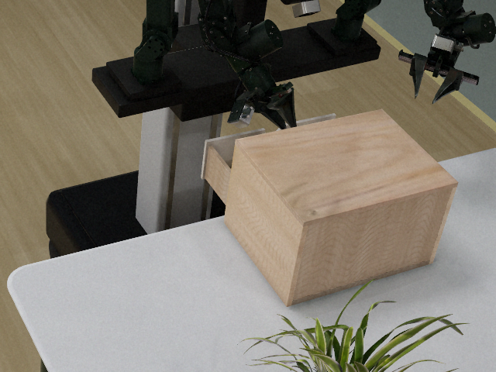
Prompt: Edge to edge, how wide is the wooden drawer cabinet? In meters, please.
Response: 0.44 m.

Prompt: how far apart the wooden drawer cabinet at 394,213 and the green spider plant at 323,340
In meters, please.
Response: 0.44 m.

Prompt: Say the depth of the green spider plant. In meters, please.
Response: 1.49 m.

